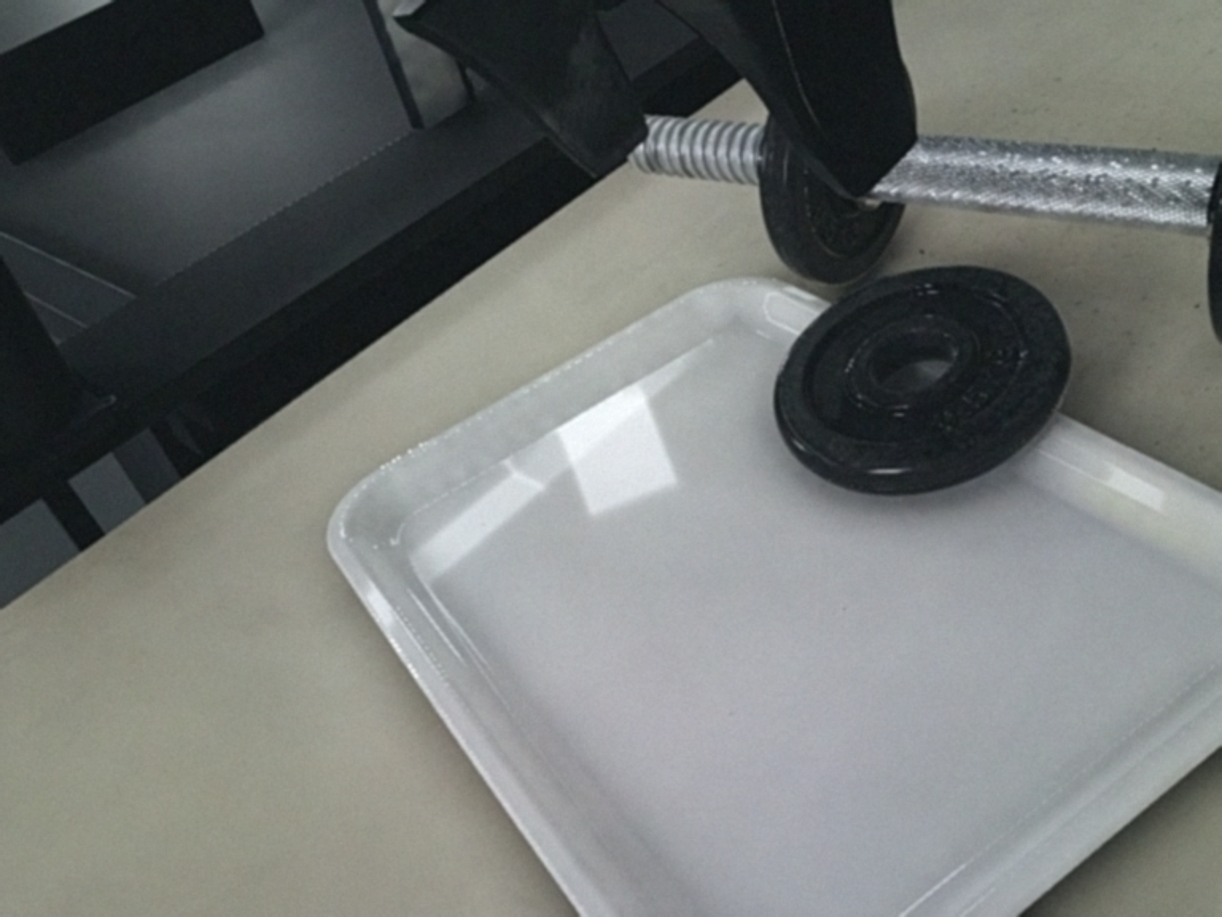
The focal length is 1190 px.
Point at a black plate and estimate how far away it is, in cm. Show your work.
Position in the image: (847, 451)
Opposite edges: (773, 412), (1072, 349)
Size in pixels = √((1072 - 773)² + (412 - 349)²) = 306 px
Physical size ≈ 9.2 cm
Depth = focal length · physical size / size in pixels = 1190 · 9.2 / 306 = 35.8 cm
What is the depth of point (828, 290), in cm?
47.2
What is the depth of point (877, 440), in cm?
36.4
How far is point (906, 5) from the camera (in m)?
0.684
